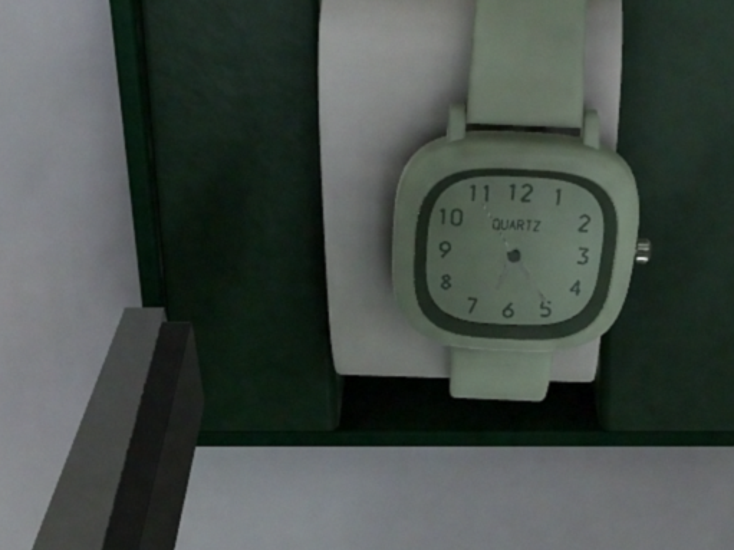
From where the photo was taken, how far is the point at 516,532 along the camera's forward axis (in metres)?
0.28

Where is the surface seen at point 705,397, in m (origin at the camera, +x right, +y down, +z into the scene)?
(0.057, 0.020, 0.219)

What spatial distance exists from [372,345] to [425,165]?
0.04 metres

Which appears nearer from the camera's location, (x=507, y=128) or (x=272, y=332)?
(x=507, y=128)

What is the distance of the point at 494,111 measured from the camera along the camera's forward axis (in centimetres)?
17.9

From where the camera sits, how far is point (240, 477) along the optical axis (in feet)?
0.91

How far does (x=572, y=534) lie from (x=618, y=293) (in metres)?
0.10

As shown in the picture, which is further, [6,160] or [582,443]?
[6,160]

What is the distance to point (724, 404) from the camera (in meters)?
0.22

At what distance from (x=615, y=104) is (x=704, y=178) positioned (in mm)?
28

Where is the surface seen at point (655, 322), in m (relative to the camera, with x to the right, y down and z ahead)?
(0.047, 0.008, 0.214)

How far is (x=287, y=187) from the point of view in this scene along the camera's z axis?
20.8 centimetres

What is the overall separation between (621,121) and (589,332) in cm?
3.3

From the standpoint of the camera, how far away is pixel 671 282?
0.692 feet

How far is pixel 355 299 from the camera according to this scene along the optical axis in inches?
8.08

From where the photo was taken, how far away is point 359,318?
0.681 ft

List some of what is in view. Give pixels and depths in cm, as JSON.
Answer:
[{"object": "pale green watch", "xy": [559, 252], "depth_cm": 18.7}]

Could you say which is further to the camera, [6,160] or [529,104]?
[6,160]
